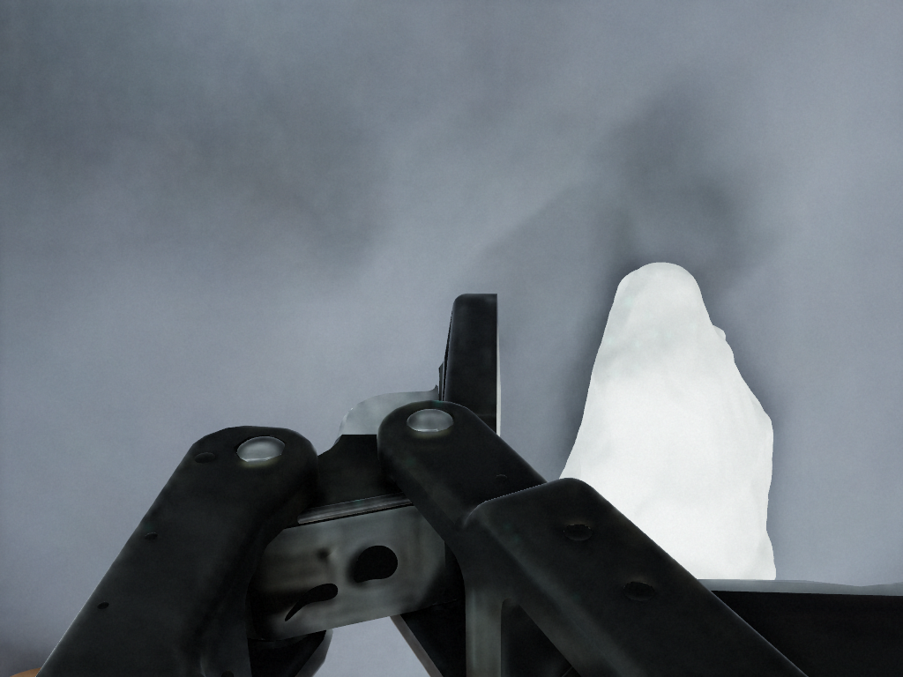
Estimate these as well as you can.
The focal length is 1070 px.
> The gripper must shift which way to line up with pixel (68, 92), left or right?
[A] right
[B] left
[B] left
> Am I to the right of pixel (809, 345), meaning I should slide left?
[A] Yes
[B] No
[B] No
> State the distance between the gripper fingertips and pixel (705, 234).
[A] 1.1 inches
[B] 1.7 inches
[A] 1.1 inches
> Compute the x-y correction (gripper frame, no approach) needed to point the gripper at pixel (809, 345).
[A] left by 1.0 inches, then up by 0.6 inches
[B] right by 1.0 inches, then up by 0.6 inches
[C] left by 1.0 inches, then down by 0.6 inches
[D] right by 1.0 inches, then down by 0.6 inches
[D] right by 1.0 inches, then down by 0.6 inches
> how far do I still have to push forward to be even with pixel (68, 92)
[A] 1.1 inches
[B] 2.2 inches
[A] 1.1 inches
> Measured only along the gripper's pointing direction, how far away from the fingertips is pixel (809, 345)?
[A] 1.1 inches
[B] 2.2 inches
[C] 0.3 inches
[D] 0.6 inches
[A] 1.1 inches
